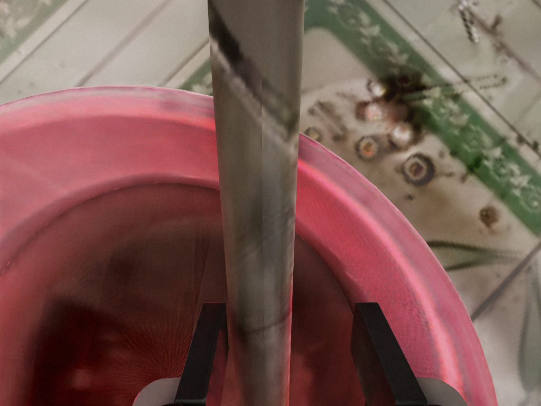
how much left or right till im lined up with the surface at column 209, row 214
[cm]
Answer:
4.1 centimeters left
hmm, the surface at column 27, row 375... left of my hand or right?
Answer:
left
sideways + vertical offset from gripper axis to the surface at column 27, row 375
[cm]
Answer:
14.0 centimeters left and 6.4 centimeters down
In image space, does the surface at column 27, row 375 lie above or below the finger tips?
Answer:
below
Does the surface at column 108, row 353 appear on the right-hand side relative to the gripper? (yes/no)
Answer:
no
